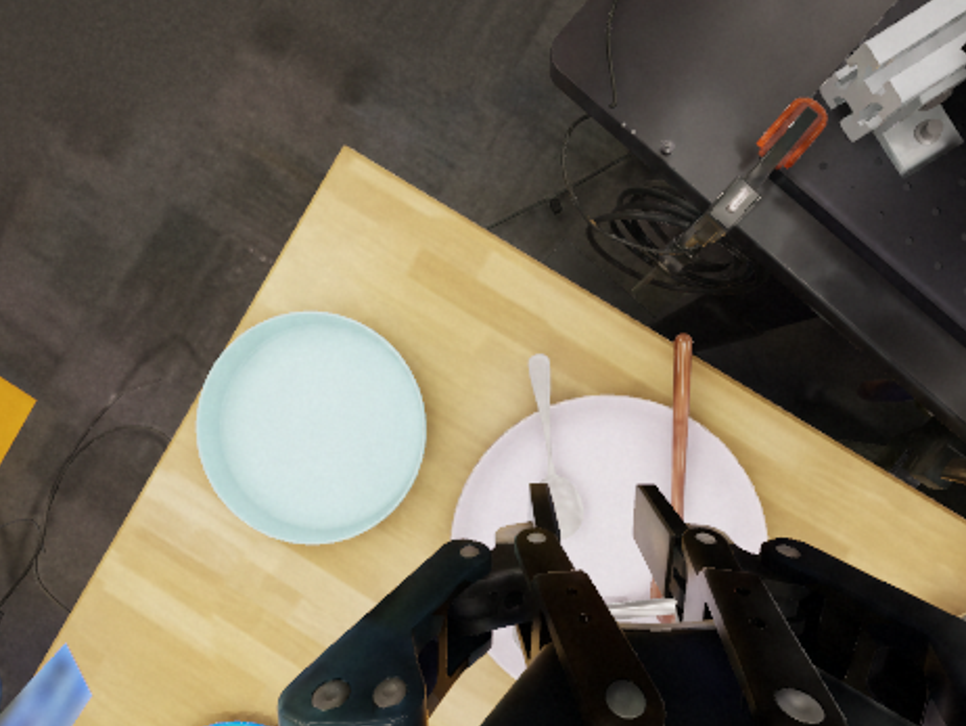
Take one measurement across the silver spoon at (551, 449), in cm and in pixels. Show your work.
True span ≈ 14.7 cm
Opposite edges: (530, 358), (571, 535)
Span in the image = sqrt((571 - 530)^2 + (535 - 358)^2) = 182 px
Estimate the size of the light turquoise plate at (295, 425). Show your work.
True span ≈ 18.8 cm
Opposite edges: (311, 311), (311, 543)
Span in the image = 543 - 311 = 232 px
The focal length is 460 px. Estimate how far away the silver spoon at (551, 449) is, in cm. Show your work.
Distance from the camera = focal length * true span / span in the image = 460 * 14.7 / 182 = 37.2 cm
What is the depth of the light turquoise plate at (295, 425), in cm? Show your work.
Distance from the camera = focal length * true span / span in the image = 460 * 18.8 / 232 = 37.3 cm
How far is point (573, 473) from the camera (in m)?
0.376
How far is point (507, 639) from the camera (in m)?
0.377
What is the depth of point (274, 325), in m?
0.370
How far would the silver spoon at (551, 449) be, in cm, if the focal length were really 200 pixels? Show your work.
Distance from the camera = focal length * true span / span in the image = 200 * 14.7 / 182 = 16.2 cm
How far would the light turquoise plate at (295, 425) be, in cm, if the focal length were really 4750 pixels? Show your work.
Distance from the camera = focal length * true span / span in the image = 4750 * 18.8 / 232 = 384.9 cm
